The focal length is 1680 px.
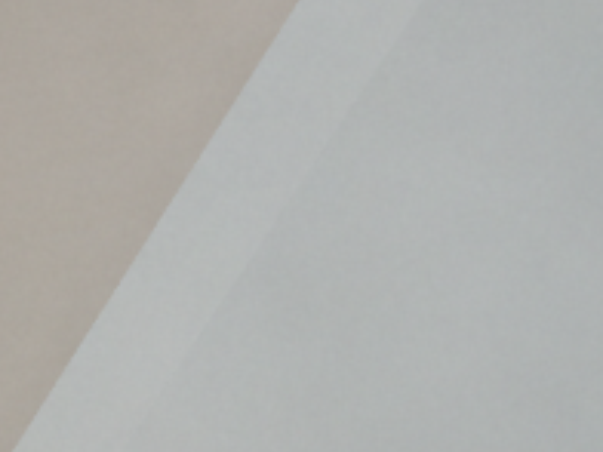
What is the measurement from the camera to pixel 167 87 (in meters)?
0.23

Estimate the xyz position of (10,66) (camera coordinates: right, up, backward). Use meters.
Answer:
(-0.039, 0.021, -0.229)

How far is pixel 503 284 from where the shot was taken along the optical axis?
0.20m

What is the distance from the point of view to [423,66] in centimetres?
22.3

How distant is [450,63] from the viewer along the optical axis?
0.22 metres

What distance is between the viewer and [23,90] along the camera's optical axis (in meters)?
0.23

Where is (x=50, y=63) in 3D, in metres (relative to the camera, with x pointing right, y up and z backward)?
(-0.033, 0.022, -0.229)

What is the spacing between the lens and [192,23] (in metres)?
0.23

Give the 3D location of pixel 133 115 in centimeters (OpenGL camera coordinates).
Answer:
(-2.2, 1.4, -22.3)

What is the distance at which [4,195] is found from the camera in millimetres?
216

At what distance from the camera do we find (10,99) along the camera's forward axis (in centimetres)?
22.6

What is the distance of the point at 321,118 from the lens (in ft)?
0.72
